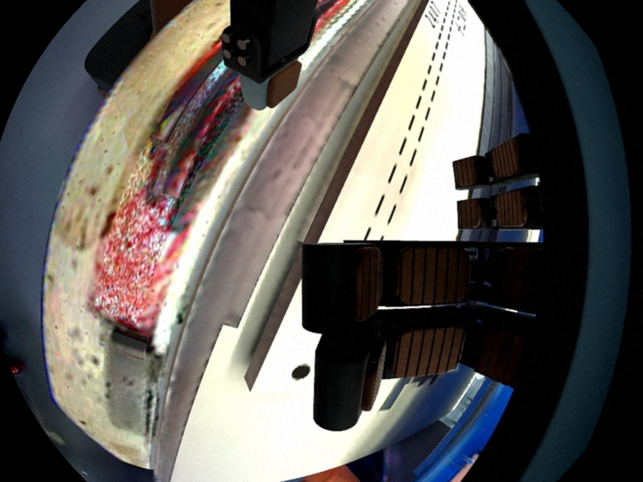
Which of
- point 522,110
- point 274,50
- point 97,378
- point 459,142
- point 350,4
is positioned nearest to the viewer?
point 274,50

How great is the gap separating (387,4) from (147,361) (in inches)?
15.62

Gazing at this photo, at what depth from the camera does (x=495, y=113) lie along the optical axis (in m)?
0.298

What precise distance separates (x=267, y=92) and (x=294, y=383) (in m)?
0.170

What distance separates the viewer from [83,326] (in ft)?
0.307

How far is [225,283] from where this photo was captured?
133 mm

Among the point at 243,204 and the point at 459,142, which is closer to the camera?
the point at 243,204

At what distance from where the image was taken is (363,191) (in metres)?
0.137

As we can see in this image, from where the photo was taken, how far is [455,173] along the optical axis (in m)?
0.135

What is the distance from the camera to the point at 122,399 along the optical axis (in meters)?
0.108

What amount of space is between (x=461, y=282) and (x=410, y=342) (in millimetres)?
25

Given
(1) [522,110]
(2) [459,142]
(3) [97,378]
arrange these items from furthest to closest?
(1) [522,110] → (2) [459,142] → (3) [97,378]

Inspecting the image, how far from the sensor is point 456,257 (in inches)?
2.47

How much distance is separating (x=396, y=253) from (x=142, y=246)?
142 mm

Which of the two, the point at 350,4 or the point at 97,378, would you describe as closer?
the point at 97,378

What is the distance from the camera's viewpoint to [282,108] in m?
0.144

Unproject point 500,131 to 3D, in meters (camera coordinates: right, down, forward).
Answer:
(0.344, -0.211, 0.317)

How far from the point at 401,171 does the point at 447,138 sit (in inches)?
5.25

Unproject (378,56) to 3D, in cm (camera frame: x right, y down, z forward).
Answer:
(5.0, -16.2, 15.4)

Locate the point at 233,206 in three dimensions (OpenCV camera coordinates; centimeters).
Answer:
(-5.2, -2.0, 12.8)

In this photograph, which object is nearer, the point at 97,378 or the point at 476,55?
the point at 97,378

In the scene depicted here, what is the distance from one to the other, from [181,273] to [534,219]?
0.202 metres

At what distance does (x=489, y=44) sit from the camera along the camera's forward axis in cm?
28.4
